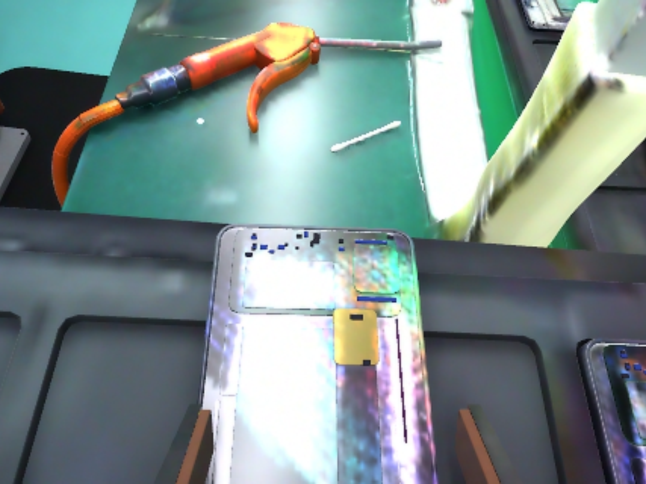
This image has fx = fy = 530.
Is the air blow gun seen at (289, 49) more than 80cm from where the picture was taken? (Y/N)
N
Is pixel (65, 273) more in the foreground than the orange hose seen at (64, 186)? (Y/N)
Y
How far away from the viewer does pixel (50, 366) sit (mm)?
188mm
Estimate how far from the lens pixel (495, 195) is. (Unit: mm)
331mm
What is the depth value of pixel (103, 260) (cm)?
20.8cm
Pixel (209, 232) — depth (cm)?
24.7cm
